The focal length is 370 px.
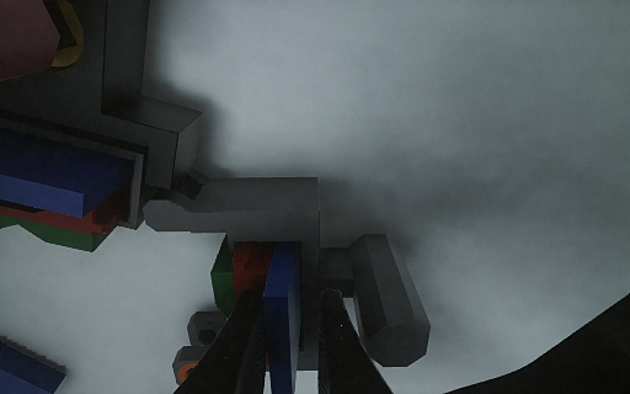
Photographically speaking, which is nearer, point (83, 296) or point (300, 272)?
point (300, 272)

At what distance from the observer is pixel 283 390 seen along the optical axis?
12.0 centimetres

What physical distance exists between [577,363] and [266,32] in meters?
0.619

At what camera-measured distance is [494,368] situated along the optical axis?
0.195m

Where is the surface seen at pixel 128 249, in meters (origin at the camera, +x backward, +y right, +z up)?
(-0.158, -0.080, -0.022)

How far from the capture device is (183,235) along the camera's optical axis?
156 mm

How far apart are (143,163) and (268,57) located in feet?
0.177

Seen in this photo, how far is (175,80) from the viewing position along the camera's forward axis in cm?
12.8

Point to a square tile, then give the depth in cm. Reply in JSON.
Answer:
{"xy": [21, 180], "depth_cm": 8.6}

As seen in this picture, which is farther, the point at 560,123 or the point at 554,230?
the point at 554,230

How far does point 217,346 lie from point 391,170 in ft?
0.295

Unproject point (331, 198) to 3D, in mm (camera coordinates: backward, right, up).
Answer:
(-149, 7, -1)

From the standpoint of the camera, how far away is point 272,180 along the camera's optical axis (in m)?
0.141

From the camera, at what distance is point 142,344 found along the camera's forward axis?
0.183 meters

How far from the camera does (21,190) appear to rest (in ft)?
0.286

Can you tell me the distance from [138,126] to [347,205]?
0.082 meters

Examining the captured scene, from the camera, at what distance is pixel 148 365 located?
0.621ft

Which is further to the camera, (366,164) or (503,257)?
(503,257)
